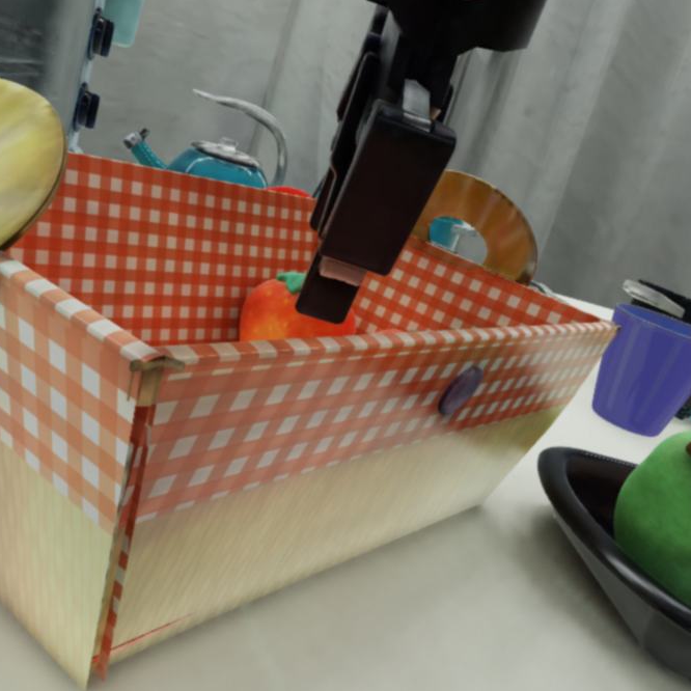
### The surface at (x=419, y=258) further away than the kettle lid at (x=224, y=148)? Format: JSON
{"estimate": false}

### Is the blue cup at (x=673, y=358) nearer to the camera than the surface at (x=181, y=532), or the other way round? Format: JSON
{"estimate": "surface at (x=181, y=532)"}

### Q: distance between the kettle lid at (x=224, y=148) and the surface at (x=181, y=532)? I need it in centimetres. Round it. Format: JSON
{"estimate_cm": 58}

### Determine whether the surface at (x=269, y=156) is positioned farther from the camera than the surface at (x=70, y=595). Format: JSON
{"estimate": true}

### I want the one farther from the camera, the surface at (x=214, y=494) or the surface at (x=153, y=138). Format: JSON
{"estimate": "surface at (x=153, y=138)"}

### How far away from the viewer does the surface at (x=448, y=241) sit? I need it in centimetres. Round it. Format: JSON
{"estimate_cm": 74}

